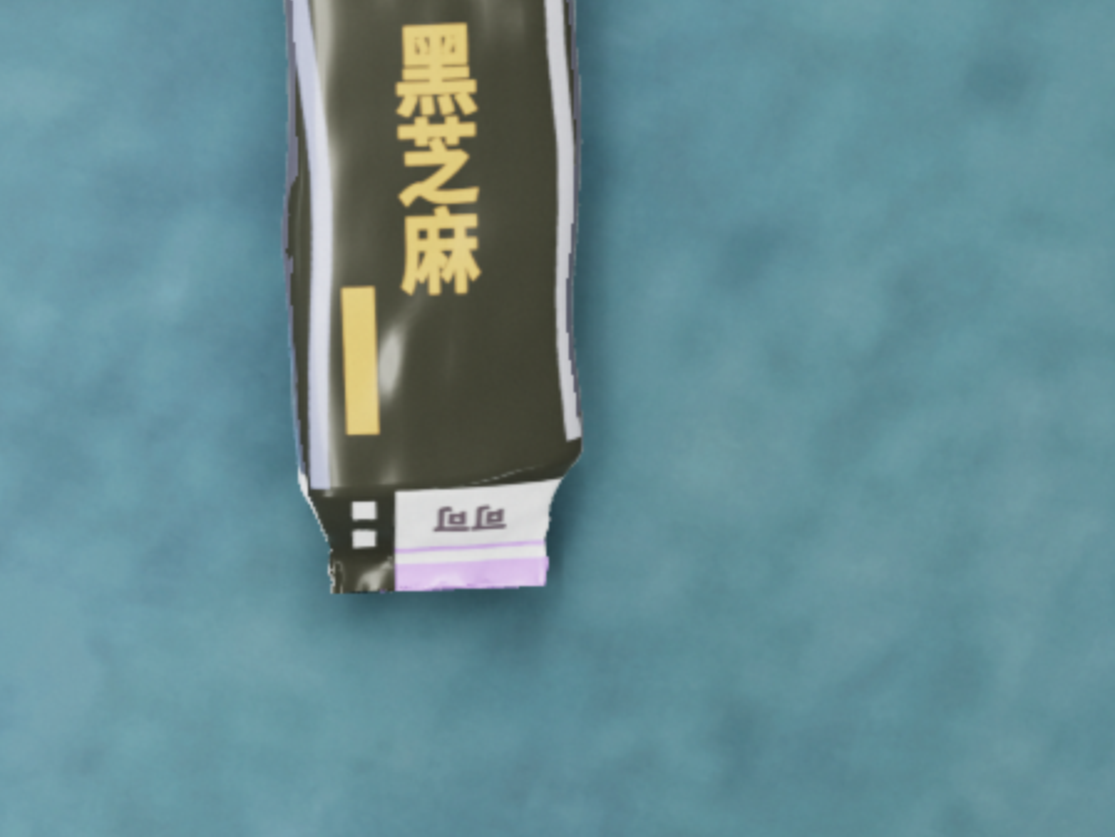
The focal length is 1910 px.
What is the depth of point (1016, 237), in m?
0.375
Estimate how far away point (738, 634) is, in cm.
39.9
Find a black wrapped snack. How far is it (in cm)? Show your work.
Location: (383, 413)
Opposite edges: (286, 181), (580, 170)
Span in pixels = √((580 - 286)² + (181 - 170)²) = 294 px
Real span ≈ 5.2 cm
Depth = focal length × real span / span in pixels = 1910 × 5.2 / 294 = 33.8 cm
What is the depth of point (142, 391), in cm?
38.2
